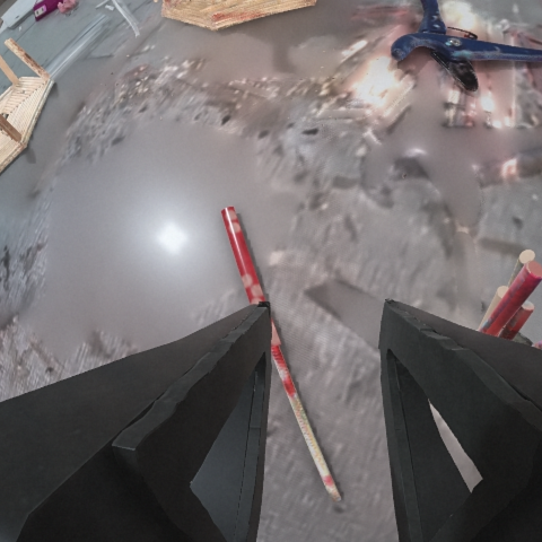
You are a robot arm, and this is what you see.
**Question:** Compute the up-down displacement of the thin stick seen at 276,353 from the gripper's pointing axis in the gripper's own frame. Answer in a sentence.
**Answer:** That's 6 cm down, gripper frame.

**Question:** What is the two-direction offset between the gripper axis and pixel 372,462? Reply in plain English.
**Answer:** 3 cm to the right and 10 cm down to line up with pixel 372,462.

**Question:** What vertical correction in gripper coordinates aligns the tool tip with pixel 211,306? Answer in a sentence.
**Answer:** The gripper's vertical error to pixel 211,306, expressed in its own frame, is 5 cm down.

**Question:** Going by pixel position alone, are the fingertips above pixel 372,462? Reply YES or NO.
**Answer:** YES.

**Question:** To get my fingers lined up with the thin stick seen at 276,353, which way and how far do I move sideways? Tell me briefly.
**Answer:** Estimate: 2 cm to the left.

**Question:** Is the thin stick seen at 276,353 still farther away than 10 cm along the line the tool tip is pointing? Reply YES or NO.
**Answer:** NO

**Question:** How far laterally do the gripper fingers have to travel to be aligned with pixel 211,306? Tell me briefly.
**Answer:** 6 cm to the left to line up with pixel 211,306.

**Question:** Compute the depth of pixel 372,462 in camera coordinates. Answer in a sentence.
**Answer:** I'd say 15 cm.

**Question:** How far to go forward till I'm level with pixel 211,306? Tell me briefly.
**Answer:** Approximately 8 cm.

